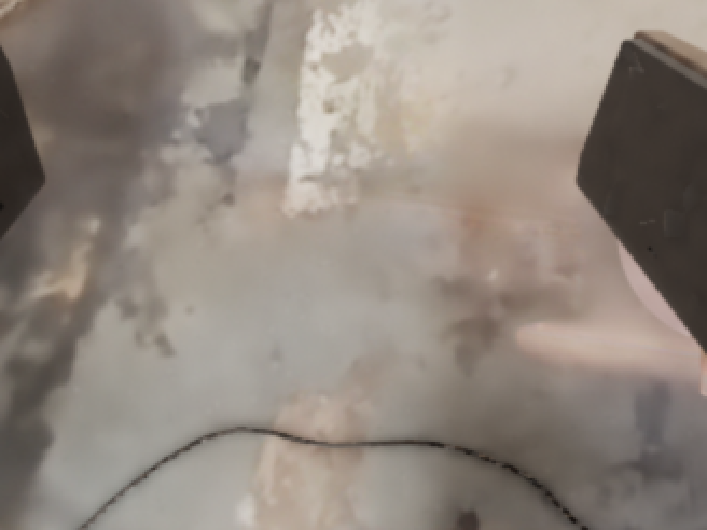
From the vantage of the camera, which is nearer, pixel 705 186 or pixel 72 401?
pixel 705 186

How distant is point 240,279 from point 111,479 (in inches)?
11.66

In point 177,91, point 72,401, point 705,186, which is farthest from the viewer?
point 177,91

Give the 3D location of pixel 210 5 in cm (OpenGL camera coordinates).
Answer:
(-21.8, 39.3, -74.1)

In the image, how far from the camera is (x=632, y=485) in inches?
28.63

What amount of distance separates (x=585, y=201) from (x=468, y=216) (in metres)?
0.167

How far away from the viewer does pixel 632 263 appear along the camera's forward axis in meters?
0.731

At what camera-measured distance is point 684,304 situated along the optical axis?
0.213 ft

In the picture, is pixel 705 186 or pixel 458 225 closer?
pixel 705 186

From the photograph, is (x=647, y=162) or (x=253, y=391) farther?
(x=253, y=391)

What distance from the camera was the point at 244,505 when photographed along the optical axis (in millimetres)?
680

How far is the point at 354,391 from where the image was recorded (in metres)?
0.706

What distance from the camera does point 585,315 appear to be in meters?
0.743

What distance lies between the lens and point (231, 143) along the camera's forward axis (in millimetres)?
723

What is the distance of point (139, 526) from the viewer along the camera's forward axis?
26.20 inches

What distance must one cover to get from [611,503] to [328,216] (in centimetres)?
51.1

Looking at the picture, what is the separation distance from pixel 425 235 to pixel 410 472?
307 millimetres

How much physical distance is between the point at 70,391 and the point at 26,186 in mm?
700

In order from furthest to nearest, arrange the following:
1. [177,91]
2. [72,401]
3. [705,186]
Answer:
[177,91] > [72,401] > [705,186]

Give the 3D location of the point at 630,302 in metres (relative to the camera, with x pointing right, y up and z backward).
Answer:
(0.372, -0.047, -0.750)

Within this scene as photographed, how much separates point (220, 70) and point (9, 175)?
731mm

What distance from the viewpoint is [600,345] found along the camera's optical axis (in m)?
0.741

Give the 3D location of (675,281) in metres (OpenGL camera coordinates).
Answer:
(0.038, -0.002, -0.066)
